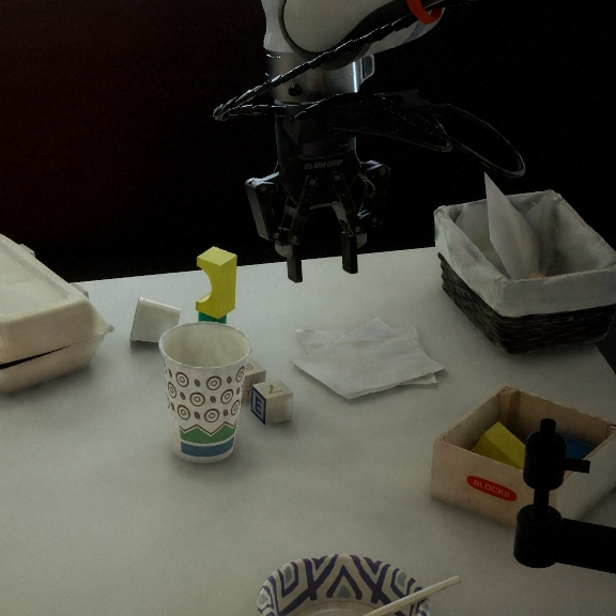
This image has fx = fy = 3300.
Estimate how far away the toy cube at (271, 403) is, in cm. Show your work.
True span ≈ 4.1 cm
Edges: (267, 381), (276, 422)
Apparent span = sqrt((276 - 267)^2 + (422 - 381)^2) = 42 px
Depth = focal length * true span / apparent span = 3300 * 4.1 / 42 = 322.1 cm
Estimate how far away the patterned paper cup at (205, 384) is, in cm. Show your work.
True span ≈ 13.5 cm
Edges: (205, 322), (205, 463)
Apparent span = 463 - 322 = 141 px
Depth = focal length * true span / apparent span = 3300 * 13.5 / 141 = 316.0 cm
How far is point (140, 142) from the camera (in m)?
3.98
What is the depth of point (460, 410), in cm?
324.2
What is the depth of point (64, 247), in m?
4.01
